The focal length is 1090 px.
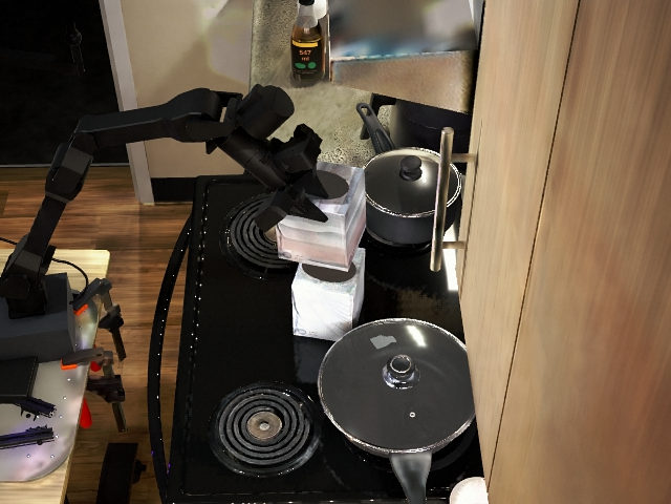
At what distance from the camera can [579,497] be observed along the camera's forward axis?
2.285 feet

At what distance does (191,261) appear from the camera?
6.665ft

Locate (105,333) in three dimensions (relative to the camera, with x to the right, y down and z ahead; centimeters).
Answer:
(-65.3, 23.1, 308.6)

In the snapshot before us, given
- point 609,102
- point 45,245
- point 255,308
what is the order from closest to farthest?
point 609,102, point 45,245, point 255,308

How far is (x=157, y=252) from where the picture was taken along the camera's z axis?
10.845ft

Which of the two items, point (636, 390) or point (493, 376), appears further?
point (493, 376)

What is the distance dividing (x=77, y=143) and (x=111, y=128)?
0.208 feet

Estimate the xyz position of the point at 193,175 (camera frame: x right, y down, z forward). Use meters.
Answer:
(-0.443, -0.237, 3.389)

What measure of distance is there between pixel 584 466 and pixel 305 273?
1.187m

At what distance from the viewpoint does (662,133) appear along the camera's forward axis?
0.516 m

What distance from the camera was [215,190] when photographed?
7.146 ft

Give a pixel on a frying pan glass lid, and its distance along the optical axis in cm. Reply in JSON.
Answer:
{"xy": [395, 386], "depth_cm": 171.5}

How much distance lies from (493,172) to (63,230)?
256.6 cm

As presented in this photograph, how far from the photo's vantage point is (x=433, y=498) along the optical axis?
168.4cm

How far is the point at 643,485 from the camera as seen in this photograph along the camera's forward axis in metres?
0.558

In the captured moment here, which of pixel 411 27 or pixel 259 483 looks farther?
pixel 259 483

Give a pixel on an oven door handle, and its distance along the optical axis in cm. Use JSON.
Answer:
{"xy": [154, 432], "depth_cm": 185.4}

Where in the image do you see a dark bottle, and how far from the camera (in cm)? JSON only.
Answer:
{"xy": [301, 53], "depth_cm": 243.9}

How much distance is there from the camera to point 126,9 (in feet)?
9.650

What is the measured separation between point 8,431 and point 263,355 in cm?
46.0
